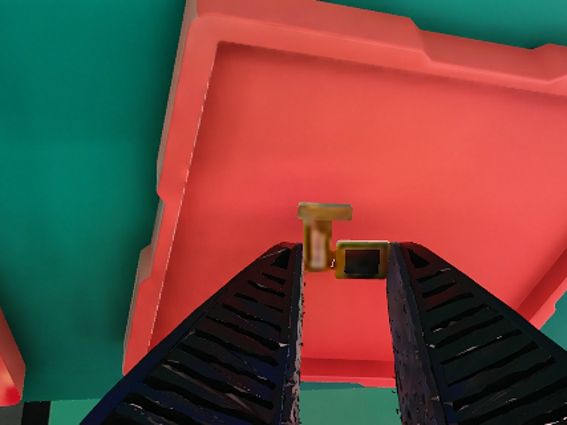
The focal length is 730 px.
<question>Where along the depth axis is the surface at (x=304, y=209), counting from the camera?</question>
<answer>113 mm.</answer>
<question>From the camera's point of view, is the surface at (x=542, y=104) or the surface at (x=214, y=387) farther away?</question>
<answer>The surface at (x=542, y=104).</answer>
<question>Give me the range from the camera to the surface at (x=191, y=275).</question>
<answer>156 mm.</answer>
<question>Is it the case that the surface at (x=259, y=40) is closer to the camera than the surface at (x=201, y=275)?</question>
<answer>Yes.</answer>
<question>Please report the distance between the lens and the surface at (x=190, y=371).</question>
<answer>95 mm.</answer>
